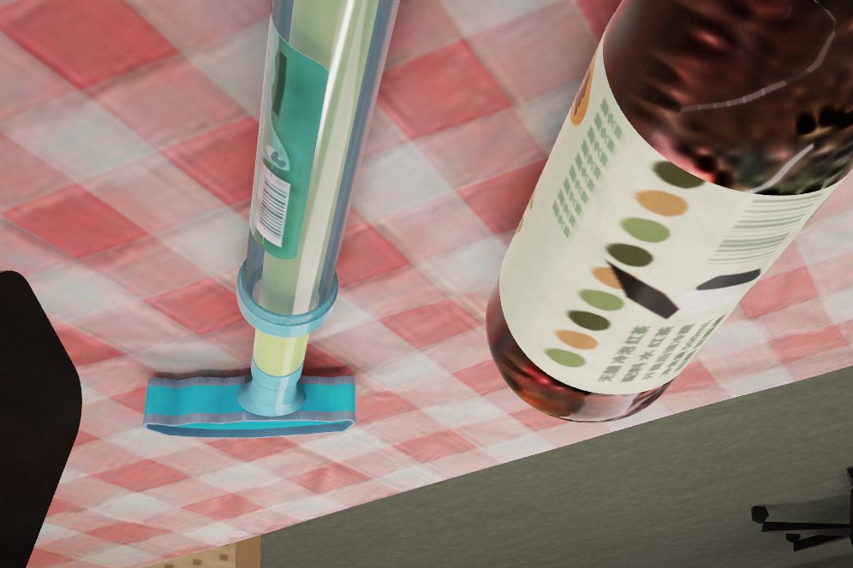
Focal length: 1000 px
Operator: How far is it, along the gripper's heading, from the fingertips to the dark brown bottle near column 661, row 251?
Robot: approx. 9.8 centimetres
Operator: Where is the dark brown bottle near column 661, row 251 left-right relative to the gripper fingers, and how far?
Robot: right 3.0 centimetres
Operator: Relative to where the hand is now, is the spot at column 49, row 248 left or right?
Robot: left
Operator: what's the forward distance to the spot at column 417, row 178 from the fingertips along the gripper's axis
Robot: approx. 16.1 centimetres
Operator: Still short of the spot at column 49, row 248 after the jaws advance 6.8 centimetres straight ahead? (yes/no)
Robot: yes
